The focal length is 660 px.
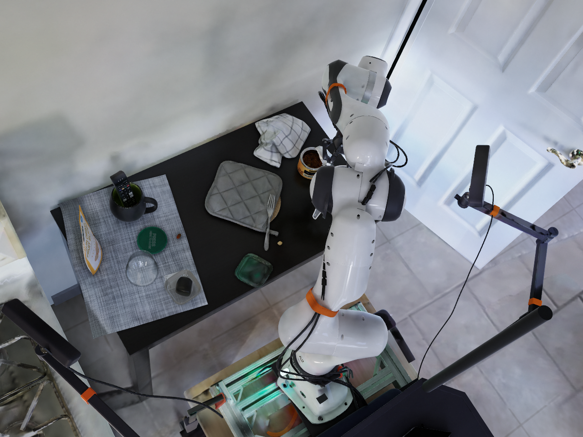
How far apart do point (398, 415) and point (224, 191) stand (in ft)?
2.743

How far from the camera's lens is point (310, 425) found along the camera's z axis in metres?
1.770

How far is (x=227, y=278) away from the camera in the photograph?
194.8 cm

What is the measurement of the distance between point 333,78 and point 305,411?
0.882 m

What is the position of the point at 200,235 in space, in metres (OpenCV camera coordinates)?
(-0.273, 0.050, 1.995)

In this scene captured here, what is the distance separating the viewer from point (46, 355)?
1339 mm

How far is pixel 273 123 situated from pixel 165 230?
0.501 metres

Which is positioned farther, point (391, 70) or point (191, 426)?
point (391, 70)

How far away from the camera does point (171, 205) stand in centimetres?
201.9

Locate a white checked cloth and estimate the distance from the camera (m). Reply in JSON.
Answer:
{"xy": [276, 140], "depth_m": 2.125}

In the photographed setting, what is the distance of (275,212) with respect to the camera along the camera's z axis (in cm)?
206.0

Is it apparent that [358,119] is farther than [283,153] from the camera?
No

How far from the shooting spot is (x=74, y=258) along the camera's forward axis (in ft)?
6.215

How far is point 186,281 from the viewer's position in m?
1.866

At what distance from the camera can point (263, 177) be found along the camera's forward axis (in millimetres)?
2098

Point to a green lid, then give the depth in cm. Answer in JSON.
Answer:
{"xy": [151, 238], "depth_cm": 195.4}

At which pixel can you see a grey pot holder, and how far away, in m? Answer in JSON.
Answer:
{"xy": [235, 197], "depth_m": 2.051}

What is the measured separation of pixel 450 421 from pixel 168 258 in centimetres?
90.4

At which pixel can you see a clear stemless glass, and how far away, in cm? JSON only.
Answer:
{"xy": [143, 275], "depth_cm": 180.6}

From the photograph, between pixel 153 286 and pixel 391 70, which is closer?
pixel 153 286

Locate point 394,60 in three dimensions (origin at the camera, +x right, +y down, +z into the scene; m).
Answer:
(0.379, -0.582, 2.440)
